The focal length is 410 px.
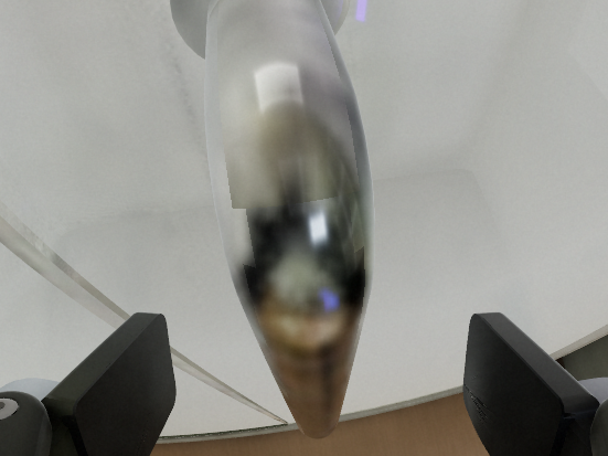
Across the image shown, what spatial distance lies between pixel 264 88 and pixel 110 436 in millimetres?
54

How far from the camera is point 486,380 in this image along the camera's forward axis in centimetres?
6.6

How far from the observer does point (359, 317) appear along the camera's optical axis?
0.193 feet

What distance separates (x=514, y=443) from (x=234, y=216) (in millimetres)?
55

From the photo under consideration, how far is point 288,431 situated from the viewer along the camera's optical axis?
3.385 ft

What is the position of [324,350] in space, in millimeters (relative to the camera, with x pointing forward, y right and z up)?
(61, 3, -19)

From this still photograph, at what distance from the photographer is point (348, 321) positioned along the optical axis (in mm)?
56

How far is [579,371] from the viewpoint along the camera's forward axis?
89.8cm

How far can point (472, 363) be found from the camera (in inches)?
2.92

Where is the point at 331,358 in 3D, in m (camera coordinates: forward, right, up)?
(0.066, 0.005, -0.022)

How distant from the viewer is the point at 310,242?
4.5 cm

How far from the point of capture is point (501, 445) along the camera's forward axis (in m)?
0.057

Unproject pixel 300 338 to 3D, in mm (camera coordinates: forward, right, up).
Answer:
(55, -1, -15)

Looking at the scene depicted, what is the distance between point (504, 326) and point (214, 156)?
2.29 inches

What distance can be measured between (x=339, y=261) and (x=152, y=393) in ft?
0.158

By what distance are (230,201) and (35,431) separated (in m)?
0.036

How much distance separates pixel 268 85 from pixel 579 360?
120.7cm

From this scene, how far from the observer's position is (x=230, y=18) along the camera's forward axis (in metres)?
0.052
